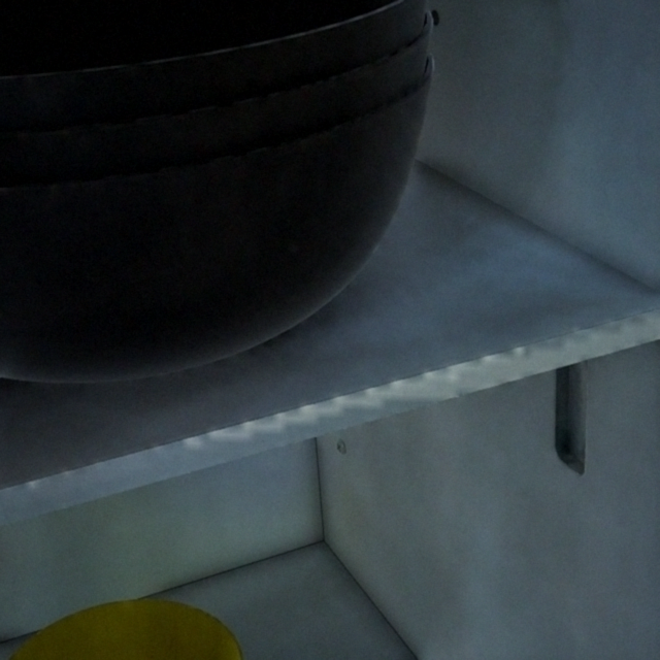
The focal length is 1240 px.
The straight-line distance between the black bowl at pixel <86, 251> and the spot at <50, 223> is 1 cm.
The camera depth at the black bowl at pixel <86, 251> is 25 cm.
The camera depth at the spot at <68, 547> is 59 cm.
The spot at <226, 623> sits 60 cm from the camera.
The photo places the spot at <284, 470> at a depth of 63 cm.
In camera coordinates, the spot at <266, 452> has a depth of 62 cm.
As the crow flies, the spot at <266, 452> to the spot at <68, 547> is 11 cm.
